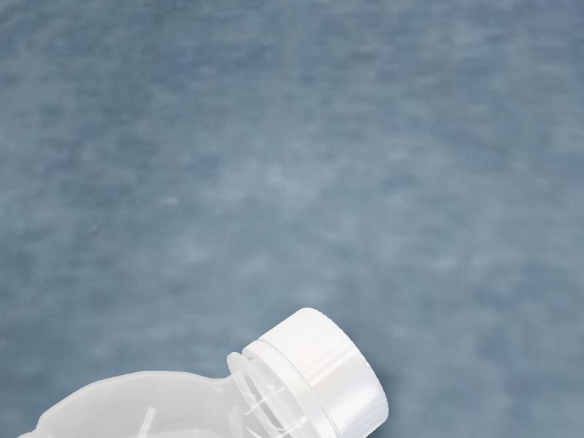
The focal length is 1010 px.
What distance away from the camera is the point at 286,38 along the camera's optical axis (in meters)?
0.337

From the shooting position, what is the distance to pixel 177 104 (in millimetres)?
325

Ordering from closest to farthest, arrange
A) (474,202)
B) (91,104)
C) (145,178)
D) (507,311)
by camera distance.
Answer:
(507,311) → (474,202) → (145,178) → (91,104)

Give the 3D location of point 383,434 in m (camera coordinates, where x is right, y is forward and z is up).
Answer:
(0.022, 0.240, -0.051)

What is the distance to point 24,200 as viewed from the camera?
0.308m

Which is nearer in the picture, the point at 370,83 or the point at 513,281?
the point at 513,281

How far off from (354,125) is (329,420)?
0.124 metres

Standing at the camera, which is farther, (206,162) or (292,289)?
(206,162)

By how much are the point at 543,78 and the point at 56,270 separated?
15.6 centimetres

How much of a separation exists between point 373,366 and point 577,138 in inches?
3.68

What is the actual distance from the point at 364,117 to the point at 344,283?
62 mm

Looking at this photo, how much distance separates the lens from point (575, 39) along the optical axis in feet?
1.032

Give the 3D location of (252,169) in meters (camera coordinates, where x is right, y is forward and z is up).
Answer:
(-0.012, 0.301, 0.015)

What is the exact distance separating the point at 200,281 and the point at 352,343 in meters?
0.080

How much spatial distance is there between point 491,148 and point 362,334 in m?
0.072

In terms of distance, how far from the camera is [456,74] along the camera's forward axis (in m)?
0.313

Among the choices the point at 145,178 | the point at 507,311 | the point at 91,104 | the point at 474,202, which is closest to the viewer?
the point at 507,311

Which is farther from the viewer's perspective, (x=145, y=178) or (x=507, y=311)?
(x=145, y=178)

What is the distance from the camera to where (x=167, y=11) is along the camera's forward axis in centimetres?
35.6

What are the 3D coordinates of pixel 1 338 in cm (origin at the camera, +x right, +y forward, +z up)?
(-7.9, 27.6, -3.3)

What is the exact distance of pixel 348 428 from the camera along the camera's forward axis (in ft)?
0.678

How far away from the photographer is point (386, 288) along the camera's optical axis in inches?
10.48

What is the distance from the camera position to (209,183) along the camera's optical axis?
0.300m
